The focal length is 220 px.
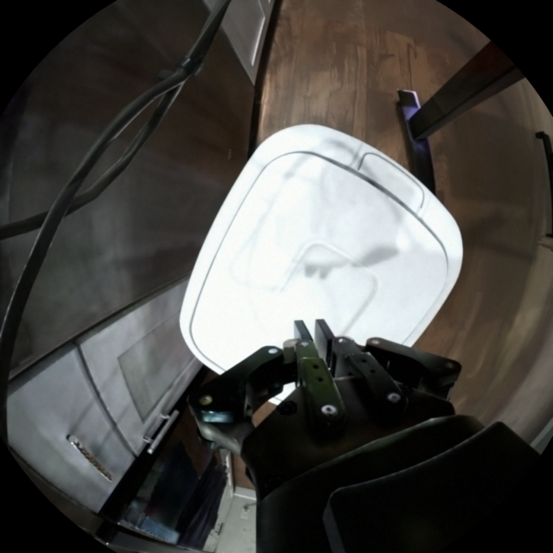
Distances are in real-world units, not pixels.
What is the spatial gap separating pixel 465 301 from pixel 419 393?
1073 mm

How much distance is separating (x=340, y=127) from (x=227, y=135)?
1.477ft

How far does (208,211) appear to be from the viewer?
49.5 centimetres

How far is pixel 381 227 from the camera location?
212 mm

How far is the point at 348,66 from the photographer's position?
574 mm

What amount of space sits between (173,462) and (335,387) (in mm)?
578

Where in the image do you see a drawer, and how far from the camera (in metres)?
[77,409], 0.166 metres

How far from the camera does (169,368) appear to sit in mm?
431

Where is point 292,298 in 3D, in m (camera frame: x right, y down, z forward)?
(0.018, 0.026, 0.251)

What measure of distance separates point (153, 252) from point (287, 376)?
0.314 meters

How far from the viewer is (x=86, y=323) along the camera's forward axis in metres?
0.197

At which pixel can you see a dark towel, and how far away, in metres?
(209,502), 0.386 metres

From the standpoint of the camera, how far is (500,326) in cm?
74.1

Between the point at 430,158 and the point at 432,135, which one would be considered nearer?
the point at 430,158

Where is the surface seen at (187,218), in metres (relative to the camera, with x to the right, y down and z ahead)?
(-0.181, -0.118, 0.411)

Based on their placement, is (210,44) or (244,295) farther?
(244,295)

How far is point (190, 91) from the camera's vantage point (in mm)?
287

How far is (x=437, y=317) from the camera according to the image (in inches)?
31.44

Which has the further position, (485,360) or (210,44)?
(485,360)
